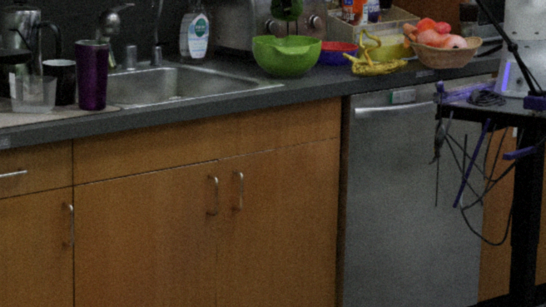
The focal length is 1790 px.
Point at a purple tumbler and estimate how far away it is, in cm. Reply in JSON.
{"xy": [95, 83], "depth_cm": 423.1}
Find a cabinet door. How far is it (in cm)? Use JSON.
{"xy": [172, 275], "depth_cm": 450.3}
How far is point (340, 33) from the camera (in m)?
5.160
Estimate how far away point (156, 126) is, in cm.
435.1
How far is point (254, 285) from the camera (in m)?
4.716
